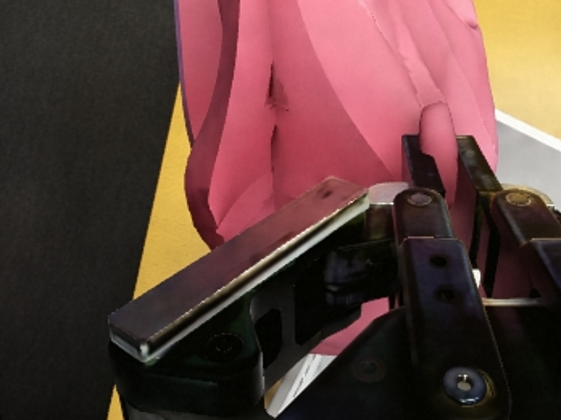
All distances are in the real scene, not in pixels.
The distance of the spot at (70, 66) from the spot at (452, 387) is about 139.5 cm.
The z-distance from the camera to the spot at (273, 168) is 19.6 cm.
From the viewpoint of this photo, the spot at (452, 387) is 7.6 cm away.
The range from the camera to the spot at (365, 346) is 9.3 cm.
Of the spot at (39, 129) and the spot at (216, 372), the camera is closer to the spot at (216, 372).
